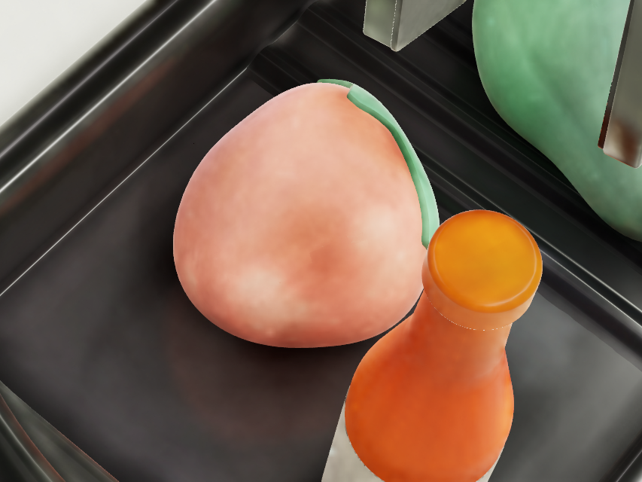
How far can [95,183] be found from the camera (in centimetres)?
40.1

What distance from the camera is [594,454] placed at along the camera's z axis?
39.0cm

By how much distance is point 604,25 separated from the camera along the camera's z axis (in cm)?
38.8

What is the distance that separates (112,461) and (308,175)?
0.235ft

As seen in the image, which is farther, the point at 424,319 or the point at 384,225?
the point at 384,225

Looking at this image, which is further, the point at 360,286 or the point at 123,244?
the point at 123,244

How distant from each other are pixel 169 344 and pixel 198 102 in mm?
60

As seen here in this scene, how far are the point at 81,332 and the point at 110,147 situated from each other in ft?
0.13

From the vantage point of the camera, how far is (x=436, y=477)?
319mm

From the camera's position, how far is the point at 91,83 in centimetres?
38.7

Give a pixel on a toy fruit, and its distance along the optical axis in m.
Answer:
[348, 184], 0.360 m

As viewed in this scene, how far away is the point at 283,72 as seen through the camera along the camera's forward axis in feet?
1.40

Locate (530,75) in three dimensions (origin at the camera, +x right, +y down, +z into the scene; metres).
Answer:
(0.045, -0.035, 0.401)

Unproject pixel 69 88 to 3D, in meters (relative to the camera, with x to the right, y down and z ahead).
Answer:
(-0.051, -0.031, 0.386)

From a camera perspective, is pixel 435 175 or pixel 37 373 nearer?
pixel 37 373

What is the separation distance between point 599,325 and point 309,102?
0.08 metres

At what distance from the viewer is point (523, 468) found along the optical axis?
0.39 meters

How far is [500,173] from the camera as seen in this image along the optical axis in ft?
1.38
